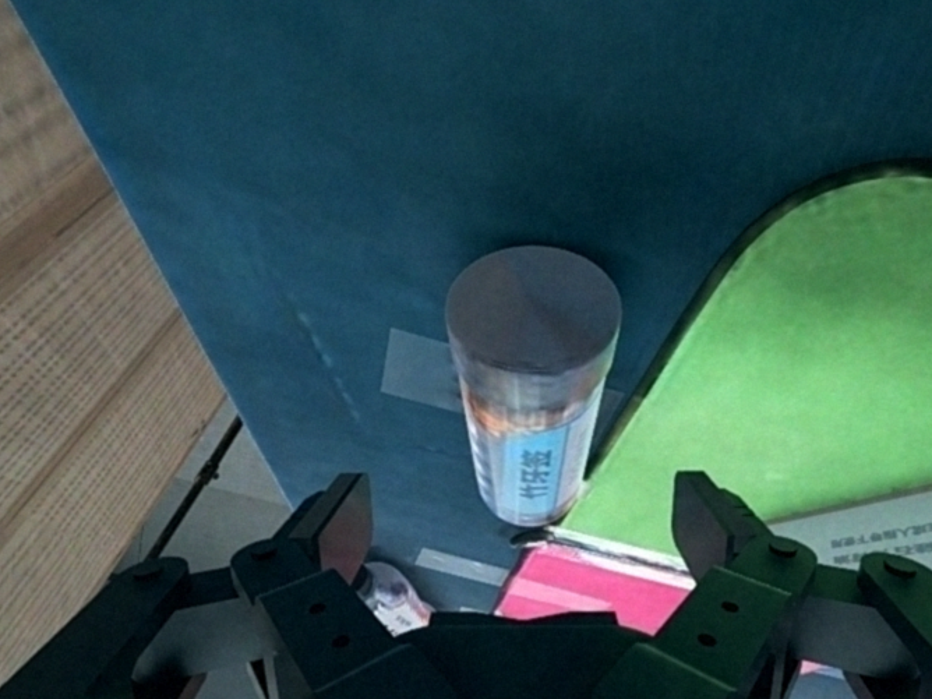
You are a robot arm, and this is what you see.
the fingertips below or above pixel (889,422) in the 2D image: Below.
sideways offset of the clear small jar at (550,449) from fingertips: Right by 1.0 cm.
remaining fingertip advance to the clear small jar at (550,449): 2.9 cm.
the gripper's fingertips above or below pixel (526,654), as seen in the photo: Above.
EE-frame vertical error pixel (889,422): Up by 0.4 cm.
